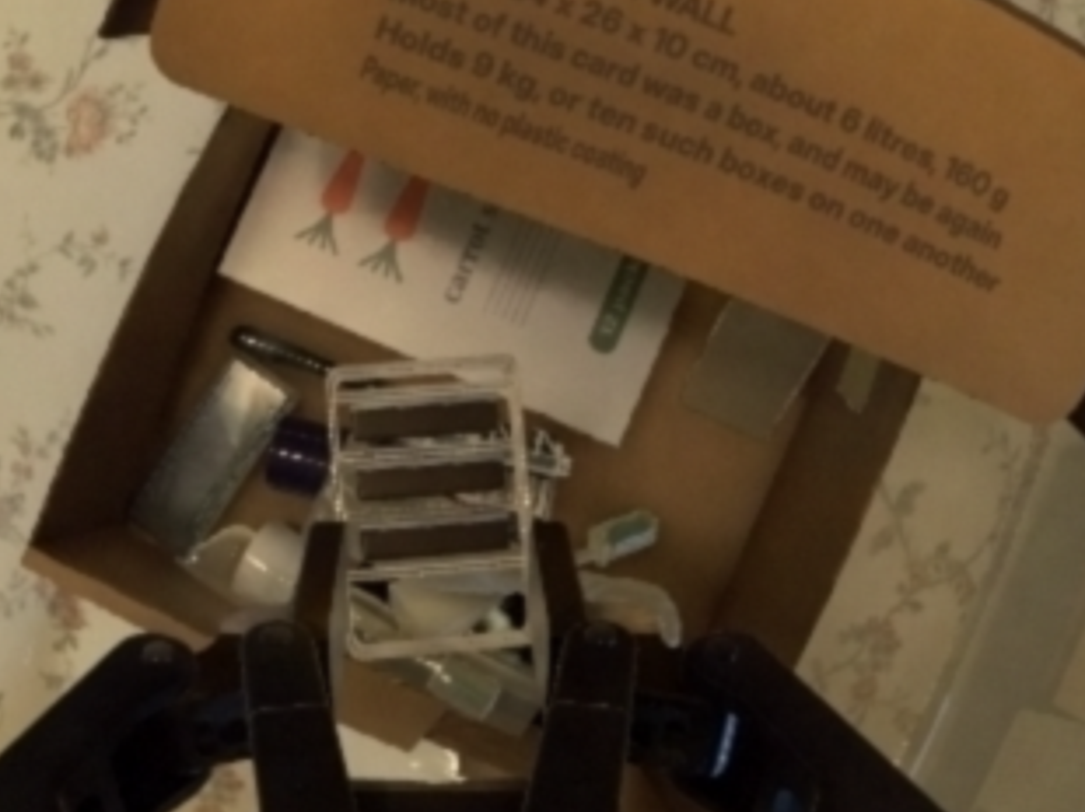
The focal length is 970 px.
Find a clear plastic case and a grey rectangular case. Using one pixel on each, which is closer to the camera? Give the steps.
Clear plastic case: pixel (463, 474), depth ≈ 19.6 cm
Grey rectangular case: pixel (218, 442), depth ≈ 42.5 cm
Compare the depths: 19.6 < 42.5
Answer: clear plastic case
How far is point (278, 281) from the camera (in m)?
0.414
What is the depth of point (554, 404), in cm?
41.0
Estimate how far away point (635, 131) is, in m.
0.225
